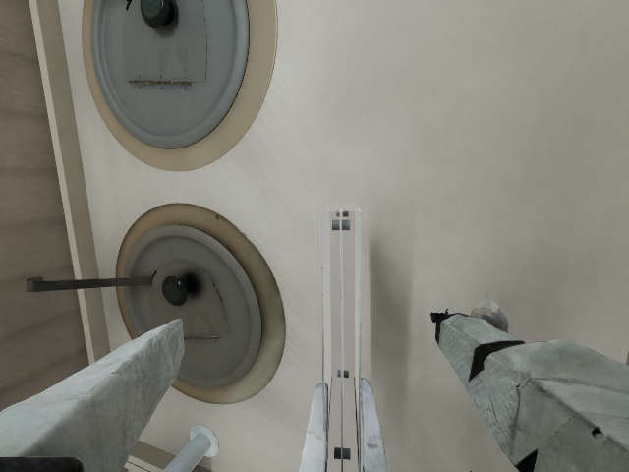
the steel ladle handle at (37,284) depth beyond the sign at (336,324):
8.3 inches
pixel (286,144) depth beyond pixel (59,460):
12.6 inches
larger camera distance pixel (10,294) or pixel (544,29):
Pixel (10,294)
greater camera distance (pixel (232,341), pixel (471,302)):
Pixel (232,341)
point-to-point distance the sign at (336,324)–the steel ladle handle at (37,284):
16.2 inches
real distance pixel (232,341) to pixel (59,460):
16.8 inches
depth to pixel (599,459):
1.8 inches
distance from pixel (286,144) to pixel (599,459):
13.5 inches
